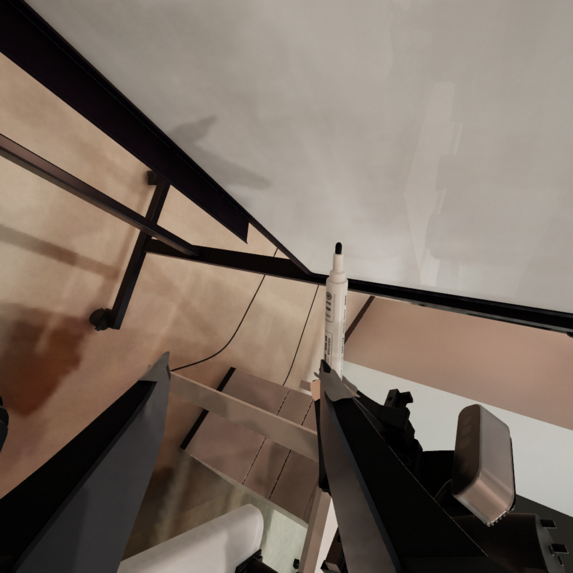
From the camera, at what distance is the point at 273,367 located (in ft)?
6.208

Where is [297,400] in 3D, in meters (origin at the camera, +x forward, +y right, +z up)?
(1.296, 0.048, -0.478)

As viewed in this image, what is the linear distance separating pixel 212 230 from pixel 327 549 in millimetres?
1095

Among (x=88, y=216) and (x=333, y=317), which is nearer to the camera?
(x=333, y=317)

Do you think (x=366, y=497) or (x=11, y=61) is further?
(x=11, y=61)

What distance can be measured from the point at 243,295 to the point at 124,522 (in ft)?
4.777

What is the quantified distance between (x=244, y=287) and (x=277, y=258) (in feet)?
2.804

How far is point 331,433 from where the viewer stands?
0.278 feet

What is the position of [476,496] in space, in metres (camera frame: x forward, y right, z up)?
(0.178, 0.109, -0.120)

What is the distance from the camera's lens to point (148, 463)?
90 mm

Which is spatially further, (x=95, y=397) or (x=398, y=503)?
(x=95, y=397)

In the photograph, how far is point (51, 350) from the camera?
83.9 centimetres

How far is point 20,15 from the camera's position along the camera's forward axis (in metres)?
0.205

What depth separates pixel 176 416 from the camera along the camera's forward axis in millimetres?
1264

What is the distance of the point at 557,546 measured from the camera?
23.1 cm

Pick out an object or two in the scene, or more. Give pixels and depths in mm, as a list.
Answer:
- whiteboard pen [331,355]: 231 mm

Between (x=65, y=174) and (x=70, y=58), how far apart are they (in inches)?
14.45

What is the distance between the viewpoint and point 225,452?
122.8 cm
